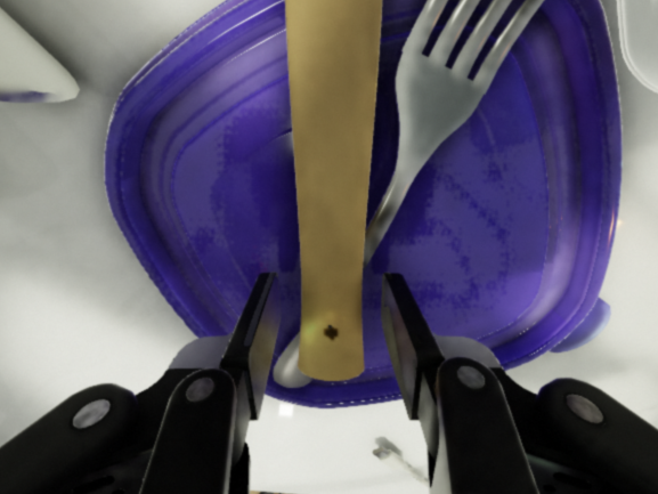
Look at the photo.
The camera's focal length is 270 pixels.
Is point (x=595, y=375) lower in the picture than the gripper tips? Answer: Yes.
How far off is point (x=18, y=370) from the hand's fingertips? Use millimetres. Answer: Roughly 185 millimetres.
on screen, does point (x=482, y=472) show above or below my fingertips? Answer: Below.
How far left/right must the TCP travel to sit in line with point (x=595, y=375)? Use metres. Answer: 0.135 metres right.
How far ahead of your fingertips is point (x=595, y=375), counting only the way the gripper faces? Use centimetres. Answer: Roughly 2.1 centimetres.
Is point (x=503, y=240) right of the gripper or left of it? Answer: Right.
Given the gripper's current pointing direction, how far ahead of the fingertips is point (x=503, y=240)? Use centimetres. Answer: Roughly 1.1 centimetres.
